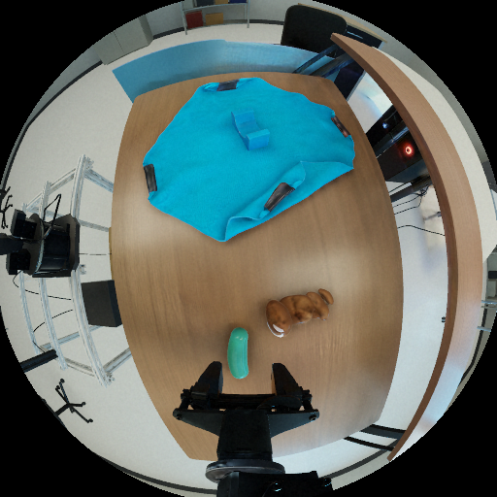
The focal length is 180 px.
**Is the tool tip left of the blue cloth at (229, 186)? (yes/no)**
no

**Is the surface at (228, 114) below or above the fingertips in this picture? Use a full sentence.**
In the picture, the surface at (228, 114) is above the fingertips.

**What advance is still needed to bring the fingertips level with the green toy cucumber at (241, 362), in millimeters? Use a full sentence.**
The remaining forward travel before the fingers are even with the green toy cucumber at (241, 362) is 35 millimeters.

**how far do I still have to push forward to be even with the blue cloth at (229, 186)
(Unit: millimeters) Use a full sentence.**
The remaining forward travel before the fingers are even with the blue cloth at (229, 186) is 58 millimeters.

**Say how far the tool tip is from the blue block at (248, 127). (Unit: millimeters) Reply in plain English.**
Straight-line range from the fingertips to the blue block at (248, 127): 297 millimeters.

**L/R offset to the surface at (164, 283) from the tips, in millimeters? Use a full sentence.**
The sideways correction needed to align the end effector with the surface at (164, 283) is 105 millimeters left.

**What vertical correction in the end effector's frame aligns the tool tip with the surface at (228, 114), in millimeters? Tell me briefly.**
It's 331 millimeters up in the gripper's frame.

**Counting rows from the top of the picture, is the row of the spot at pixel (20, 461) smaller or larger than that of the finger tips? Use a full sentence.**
The row number is larger for the spot at pixel (20, 461).

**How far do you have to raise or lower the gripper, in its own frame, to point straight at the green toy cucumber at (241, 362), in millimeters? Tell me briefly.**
It's 11 millimeters down.

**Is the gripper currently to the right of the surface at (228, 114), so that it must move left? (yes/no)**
yes

